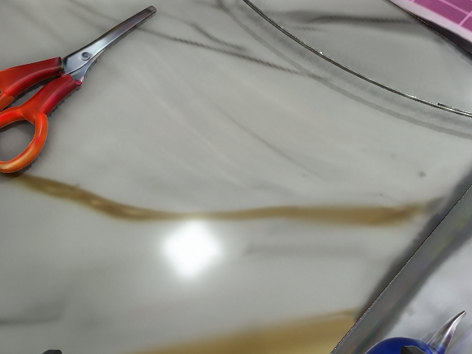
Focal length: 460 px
[request] Please say distance from gripper finger tip until the red handled scissors at pixel column 16, row 79.
[a] 8.5 centimeters
[b] 13.1 centimeters
[c] 31.2 centimeters
[d] 20.2 centimeters
[reply] d
[request] you're the gripper. is pixel column 76, row 341 less than 6.2 centimeters from your fingertips?
[a] Yes
[b] No
[reply] b
[request] I'm aiming for pixel column 429, row 138: left or right from here?
[a] right
[b] left
[reply] a
[request] For alignment with pixel column 436, row 97, would you move the gripper left or right?
[a] left
[b] right
[reply] b
